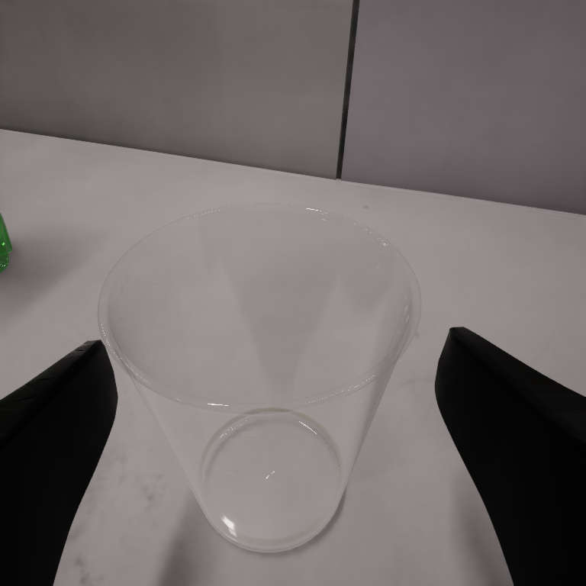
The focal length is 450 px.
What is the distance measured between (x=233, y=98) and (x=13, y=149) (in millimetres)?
212

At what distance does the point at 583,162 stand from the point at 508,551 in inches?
11.71

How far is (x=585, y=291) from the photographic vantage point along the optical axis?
0.256 meters

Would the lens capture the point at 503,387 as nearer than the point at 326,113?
Yes

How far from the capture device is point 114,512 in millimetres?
158

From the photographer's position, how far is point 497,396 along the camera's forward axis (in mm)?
94

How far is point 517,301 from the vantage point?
24.8cm

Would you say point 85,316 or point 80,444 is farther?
point 85,316

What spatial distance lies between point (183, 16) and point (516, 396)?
1.120 feet

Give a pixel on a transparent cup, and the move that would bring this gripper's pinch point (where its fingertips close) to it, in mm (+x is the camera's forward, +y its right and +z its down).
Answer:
[223,330], offset (33, -20, -7)

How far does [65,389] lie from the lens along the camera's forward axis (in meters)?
0.094

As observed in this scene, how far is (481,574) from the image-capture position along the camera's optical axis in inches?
5.69

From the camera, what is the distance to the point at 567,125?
0.958 feet

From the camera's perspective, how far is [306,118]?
1.106ft

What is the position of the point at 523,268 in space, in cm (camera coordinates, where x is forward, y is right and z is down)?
(27.2, 14.0, -1.5)

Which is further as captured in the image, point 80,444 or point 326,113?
point 326,113

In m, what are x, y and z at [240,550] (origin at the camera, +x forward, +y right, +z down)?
(0.149, -0.017, 0.086)

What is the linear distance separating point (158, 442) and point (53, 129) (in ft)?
1.198
